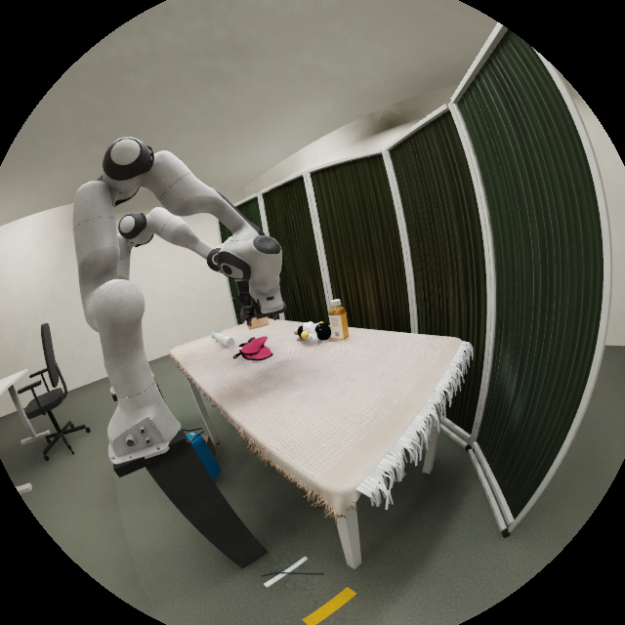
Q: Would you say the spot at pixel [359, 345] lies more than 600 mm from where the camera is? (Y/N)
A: Y
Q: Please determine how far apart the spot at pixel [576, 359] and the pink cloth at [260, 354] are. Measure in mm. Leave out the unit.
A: 1058
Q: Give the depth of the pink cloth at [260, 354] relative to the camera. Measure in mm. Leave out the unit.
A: 933
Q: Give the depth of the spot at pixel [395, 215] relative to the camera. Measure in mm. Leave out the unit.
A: 1207
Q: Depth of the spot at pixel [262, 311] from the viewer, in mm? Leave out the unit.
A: 631
